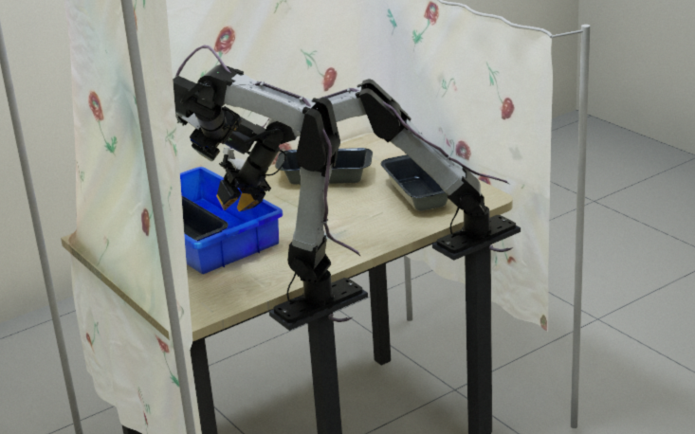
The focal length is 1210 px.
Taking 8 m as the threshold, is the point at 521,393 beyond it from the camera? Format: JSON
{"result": false}

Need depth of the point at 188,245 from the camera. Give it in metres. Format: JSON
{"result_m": 2.83}

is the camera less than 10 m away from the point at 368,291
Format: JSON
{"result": true}

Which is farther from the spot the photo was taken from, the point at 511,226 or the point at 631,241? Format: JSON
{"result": "point at 631,241"}

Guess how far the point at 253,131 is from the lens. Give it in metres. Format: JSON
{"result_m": 2.80}

